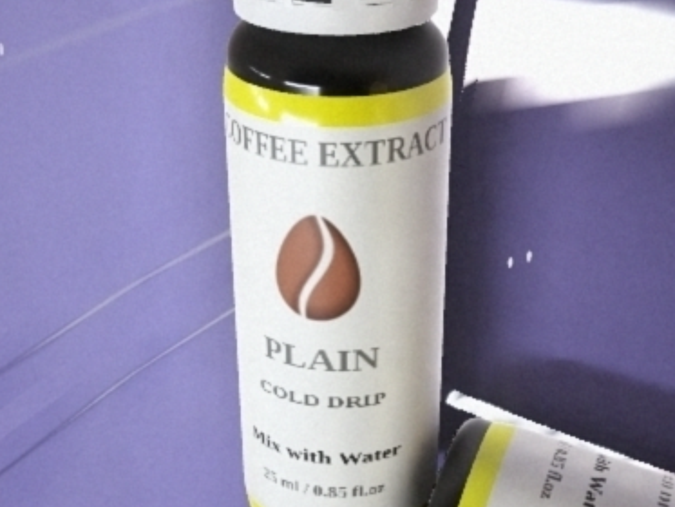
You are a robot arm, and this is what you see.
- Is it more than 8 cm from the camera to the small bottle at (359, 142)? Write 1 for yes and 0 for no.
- 1
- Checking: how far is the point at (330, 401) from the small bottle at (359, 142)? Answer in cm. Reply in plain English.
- A string stretched from the point at (330, 401) to the small bottle at (359, 142) would measure 3.0 cm.
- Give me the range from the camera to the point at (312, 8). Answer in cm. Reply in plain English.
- From where the picture was taken, the point at (312, 8) is about 11.0 cm away.
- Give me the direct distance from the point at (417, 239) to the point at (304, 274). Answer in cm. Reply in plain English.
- The estimated distance from the point at (304, 274) to the point at (417, 239) is 1.2 cm.
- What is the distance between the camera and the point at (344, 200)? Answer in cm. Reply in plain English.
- The z-distance from the camera to the point at (344, 200) is 11.7 cm.
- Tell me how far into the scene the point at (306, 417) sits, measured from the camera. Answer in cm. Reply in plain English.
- The point at (306, 417) has a depth from the camera of 13.0 cm.
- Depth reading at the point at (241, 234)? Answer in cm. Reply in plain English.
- The camera depth at the point at (241, 234) is 12.6 cm.
